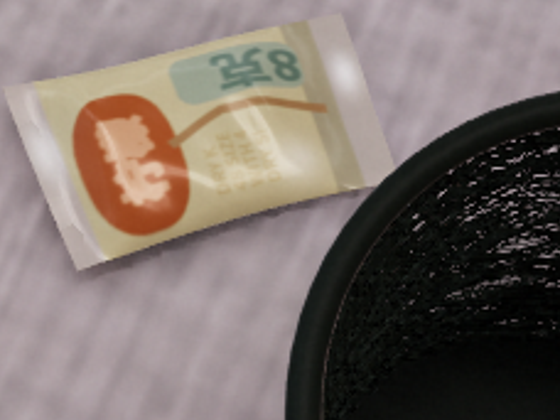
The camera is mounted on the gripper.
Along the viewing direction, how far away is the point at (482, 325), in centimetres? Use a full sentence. The estimated depth of the point at (482, 325) from the camera is 31.1 cm.
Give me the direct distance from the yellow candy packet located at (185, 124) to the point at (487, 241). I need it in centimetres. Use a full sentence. distance from the yellow candy packet located at (185, 124) to the point at (487, 241) is roughly 7.8 cm
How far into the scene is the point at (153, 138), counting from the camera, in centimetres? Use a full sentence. Measured from the camera, the point at (153, 138) is 32.5 cm away.
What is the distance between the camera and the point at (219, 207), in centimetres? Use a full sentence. The point at (219, 207) appears at a camera distance of 32.4 cm.
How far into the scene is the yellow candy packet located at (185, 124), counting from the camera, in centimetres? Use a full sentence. The photo places the yellow candy packet located at (185, 124) at a depth of 32.7 cm.
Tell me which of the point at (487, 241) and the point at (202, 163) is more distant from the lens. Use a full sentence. Seen from the camera, of the point at (487, 241) and the point at (202, 163) the further one is the point at (202, 163).
